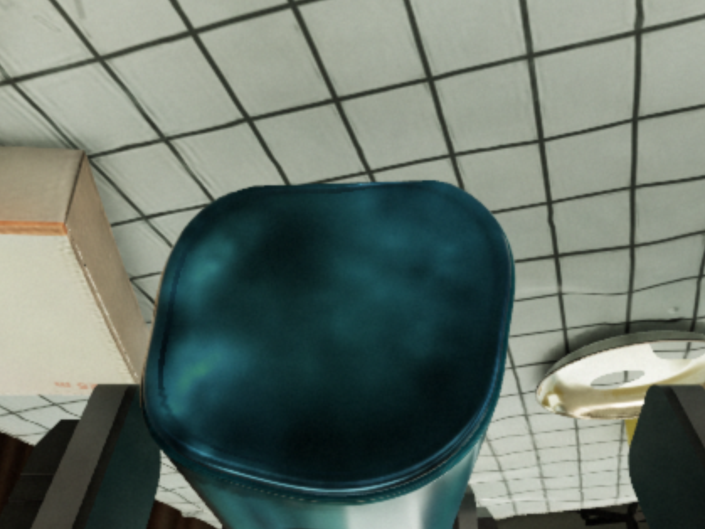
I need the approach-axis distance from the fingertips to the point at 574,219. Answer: 8.4 in
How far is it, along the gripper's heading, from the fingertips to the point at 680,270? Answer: 9.1 in
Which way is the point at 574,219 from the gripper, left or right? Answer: Right
